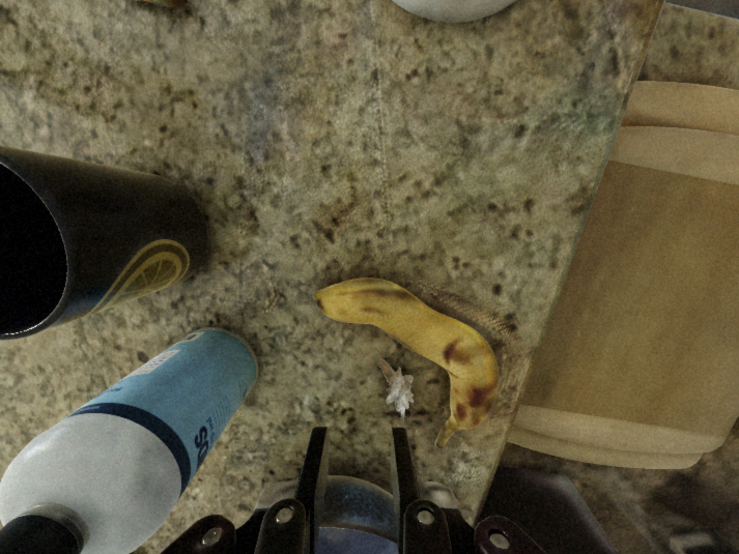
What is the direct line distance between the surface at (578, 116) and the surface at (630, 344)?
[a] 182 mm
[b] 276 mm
[b] 276 mm
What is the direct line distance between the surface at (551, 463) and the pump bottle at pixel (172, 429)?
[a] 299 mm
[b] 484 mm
[b] 484 mm
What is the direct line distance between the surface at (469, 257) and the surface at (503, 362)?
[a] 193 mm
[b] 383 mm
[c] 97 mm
[c] 97 mm
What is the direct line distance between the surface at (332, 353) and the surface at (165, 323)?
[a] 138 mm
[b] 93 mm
[a] 138 mm
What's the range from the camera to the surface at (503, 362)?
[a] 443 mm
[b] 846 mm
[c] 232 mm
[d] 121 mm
[c] 232 mm
